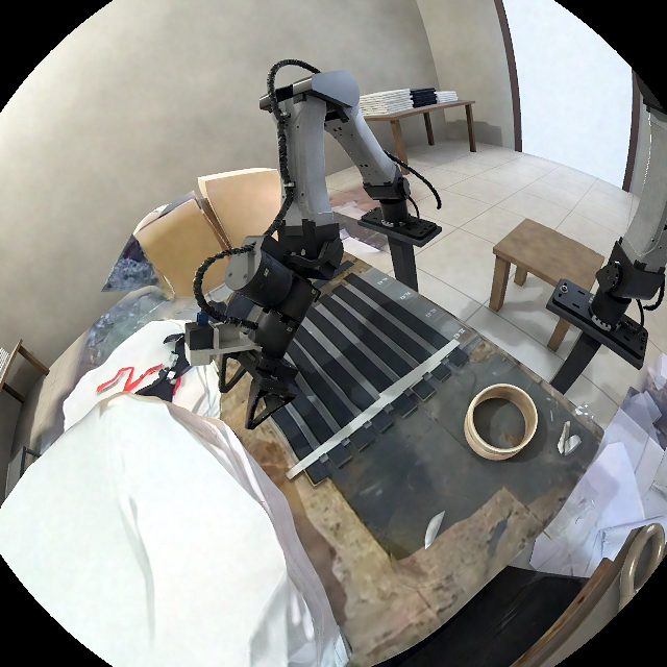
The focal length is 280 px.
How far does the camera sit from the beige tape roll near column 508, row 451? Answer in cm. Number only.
24.1
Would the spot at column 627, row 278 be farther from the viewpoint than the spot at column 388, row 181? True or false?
False.
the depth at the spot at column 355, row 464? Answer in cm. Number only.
32.4
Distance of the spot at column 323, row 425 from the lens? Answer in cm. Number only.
36.6
